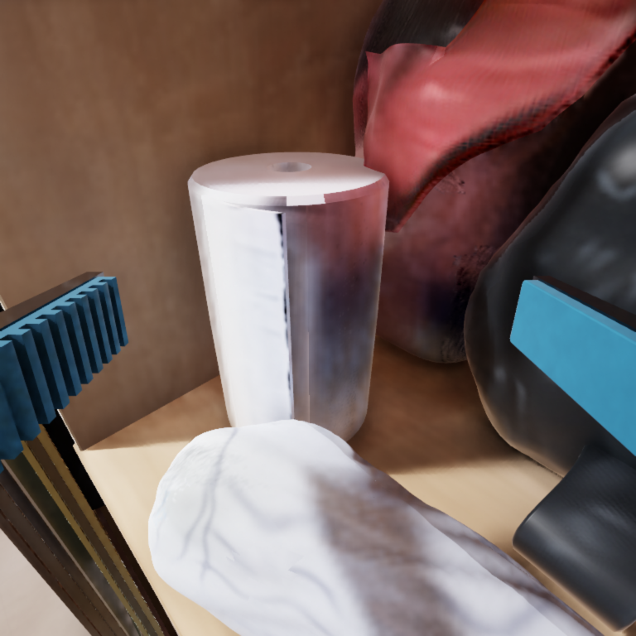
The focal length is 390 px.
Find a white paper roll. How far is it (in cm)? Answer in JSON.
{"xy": [296, 287], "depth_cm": 14.0}
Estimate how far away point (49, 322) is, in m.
0.065
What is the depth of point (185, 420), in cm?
21.5
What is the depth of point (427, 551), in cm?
10.0
